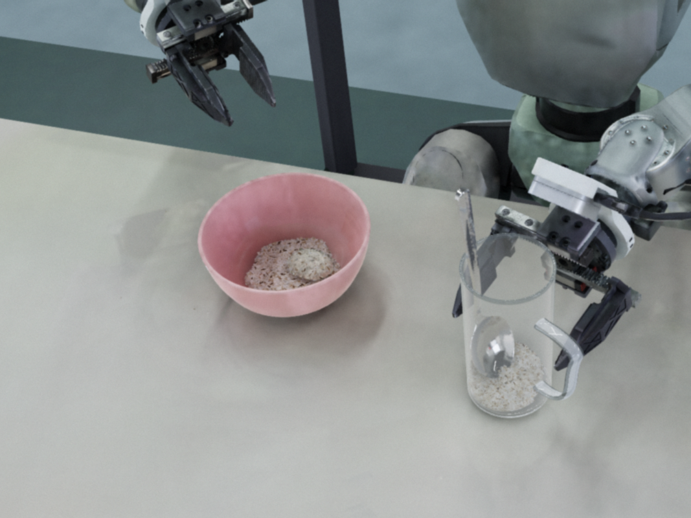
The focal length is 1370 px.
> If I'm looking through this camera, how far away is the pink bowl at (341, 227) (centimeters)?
110.4 cm
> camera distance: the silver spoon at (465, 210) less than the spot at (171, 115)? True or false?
true
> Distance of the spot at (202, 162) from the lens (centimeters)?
121.4 cm
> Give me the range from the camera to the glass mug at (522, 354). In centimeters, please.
93.1 cm
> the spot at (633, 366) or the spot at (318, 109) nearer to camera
the spot at (633, 366)
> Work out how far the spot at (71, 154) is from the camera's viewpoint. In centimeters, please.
123.8 cm
